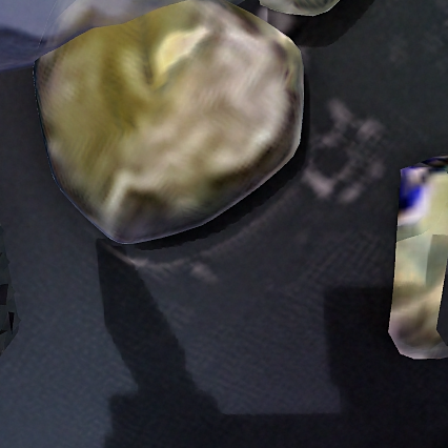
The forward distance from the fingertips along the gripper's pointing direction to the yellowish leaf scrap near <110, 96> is 0.02 m.
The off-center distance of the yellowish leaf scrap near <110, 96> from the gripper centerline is 0.02 m left.
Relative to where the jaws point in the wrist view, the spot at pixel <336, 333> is 0.04 m down.
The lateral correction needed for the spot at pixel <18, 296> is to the left.
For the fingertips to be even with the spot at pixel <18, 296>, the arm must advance 0.03 m.
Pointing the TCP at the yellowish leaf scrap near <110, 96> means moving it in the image up.
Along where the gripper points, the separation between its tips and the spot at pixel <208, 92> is 0.02 m.
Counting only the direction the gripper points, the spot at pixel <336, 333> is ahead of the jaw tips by 0.03 m.
